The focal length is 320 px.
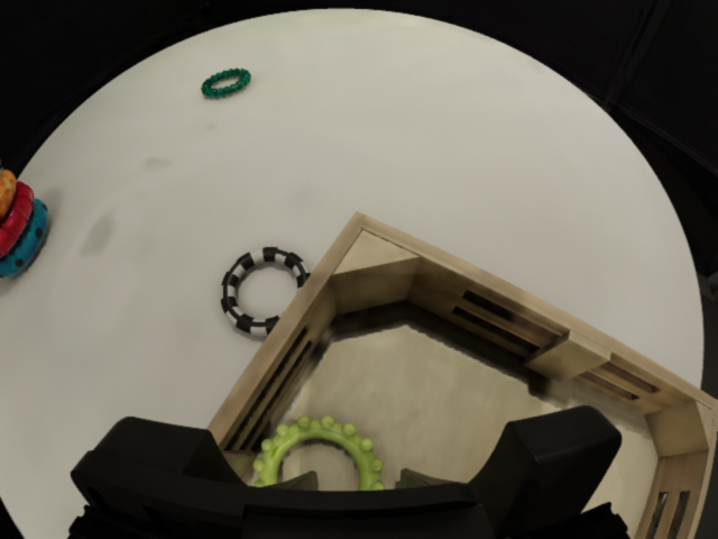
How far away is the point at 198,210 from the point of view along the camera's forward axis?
236mm

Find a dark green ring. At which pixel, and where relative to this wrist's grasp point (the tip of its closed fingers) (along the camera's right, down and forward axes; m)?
[246,74], offset (-0.139, -0.339, 0.199)

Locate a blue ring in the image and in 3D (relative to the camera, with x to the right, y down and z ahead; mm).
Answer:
(26, 250), at (-323, -18, 196)

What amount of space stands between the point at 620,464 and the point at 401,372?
6.79 inches

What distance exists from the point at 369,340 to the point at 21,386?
29.2cm

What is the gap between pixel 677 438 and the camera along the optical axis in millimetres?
121

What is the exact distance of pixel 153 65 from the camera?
1.330ft

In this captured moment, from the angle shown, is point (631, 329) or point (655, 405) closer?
point (655, 405)

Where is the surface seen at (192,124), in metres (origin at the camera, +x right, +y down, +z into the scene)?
(-0.182, -0.159, 0.299)

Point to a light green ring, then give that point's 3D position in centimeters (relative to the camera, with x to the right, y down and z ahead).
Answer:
[368, 481], at (0.5, 10.5, 13.7)

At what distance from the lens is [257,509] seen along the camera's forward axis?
3.0 centimetres

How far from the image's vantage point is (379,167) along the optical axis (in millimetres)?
261

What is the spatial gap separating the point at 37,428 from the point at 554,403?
1.212ft

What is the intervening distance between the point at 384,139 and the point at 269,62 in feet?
0.782

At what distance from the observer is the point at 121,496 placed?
29mm

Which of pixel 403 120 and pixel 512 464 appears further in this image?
pixel 403 120

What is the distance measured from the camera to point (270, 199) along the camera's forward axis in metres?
0.242

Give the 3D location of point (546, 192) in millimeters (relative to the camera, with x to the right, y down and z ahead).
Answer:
(171, -70, 256)

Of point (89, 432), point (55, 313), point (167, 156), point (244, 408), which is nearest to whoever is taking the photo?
point (244, 408)

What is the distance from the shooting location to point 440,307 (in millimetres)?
185
